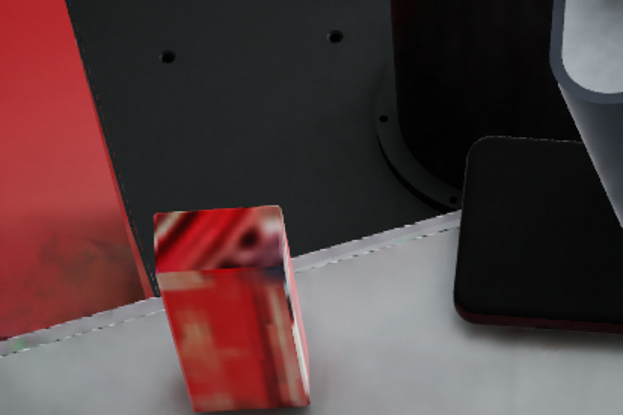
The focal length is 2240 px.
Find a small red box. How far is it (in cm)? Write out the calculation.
Pixel: (204, 287)
Edge pixels: (168, 321), (297, 297)
Size in pixels = sqrt((297 - 168)**2 + (321 - 297)**2) = 131 px
Actual size ~ 4.4 cm
Depth = focal length * actual size / size in pixels = 2240 * 4.4 / 131 = 75.2 cm
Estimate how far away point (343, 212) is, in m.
1.652
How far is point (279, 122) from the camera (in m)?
1.688
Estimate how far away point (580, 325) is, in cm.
80.9
